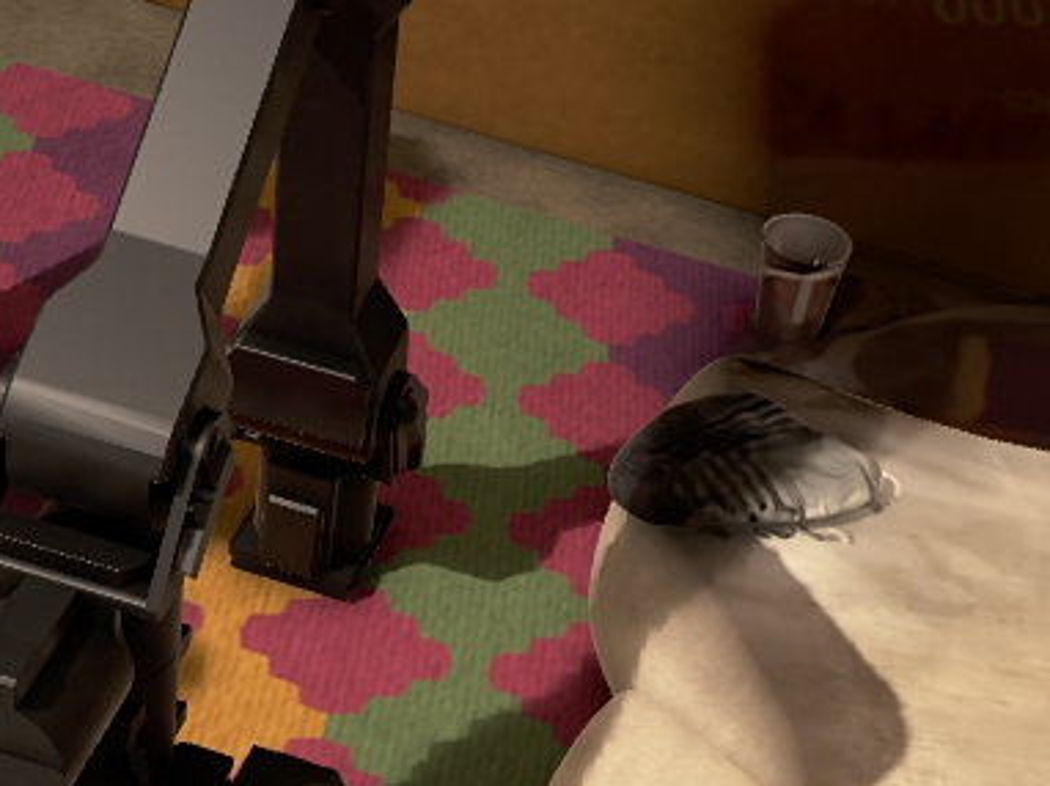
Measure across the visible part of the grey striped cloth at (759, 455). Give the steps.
Physical size ≈ 12.5 cm
Edge pixels: (613, 463), (860, 451)
Apparent size = √((860 − 613)² + (463 − 451)²) = 247 px
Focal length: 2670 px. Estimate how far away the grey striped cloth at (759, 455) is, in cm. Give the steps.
Depth = focal length × physical size / apparent size = 2670 × 12.5 / 247 = 135.1 cm
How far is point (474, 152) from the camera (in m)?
1.594
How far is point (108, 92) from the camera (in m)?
1.583
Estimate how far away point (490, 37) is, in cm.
156.2
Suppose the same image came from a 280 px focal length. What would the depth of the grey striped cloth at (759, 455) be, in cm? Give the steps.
Depth = focal length × physical size / apparent size = 280 × 12.5 / 247 = 14.2 cm
